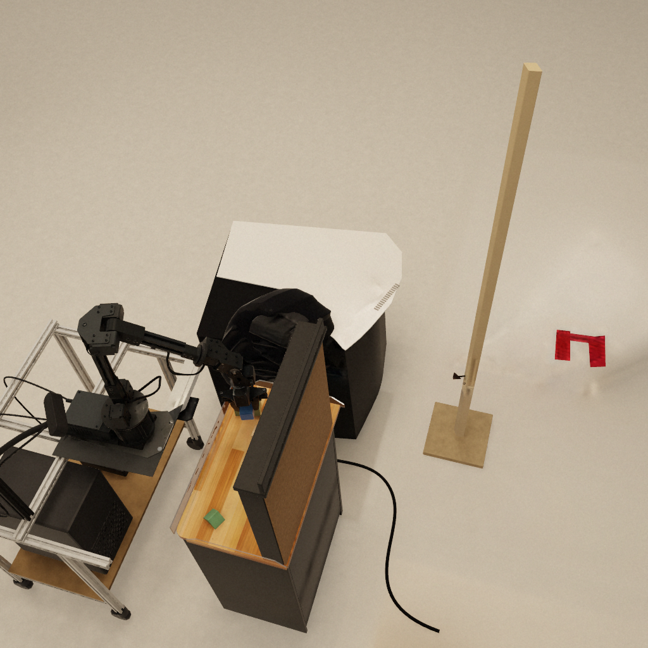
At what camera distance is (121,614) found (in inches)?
76.39

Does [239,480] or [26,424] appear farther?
[26,424]

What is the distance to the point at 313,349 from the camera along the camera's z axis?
1.366 metres

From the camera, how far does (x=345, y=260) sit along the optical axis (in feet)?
6.755

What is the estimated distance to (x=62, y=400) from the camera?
4.439 ft

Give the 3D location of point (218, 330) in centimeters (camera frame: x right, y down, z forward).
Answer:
(-27.7, 1.7, 194.7)

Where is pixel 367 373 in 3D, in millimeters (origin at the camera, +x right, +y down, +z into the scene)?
(126, 143, 2166)

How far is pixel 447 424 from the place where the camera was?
89.50 inches

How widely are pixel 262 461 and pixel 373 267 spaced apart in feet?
2.948

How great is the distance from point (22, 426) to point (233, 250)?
28.57 inches

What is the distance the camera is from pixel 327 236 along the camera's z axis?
211.6 centimetres

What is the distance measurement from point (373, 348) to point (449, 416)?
35.0cm

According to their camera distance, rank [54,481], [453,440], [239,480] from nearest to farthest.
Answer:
1. [239,480]
2. [54,481]
3. [453,440]

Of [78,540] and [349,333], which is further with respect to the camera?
[349,333]

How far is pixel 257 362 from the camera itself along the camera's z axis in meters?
1.920

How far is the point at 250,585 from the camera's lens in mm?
1725

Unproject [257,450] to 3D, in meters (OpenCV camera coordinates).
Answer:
(-0.113, 0.216, 1.275)

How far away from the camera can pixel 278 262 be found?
81.40 inches

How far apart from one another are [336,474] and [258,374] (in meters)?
0.332

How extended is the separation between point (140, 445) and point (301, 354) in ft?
1.646

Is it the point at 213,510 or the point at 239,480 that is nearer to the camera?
the point at 239,480

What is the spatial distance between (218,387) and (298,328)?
78.6 centimetres

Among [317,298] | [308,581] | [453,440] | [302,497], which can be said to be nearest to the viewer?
[302,497]
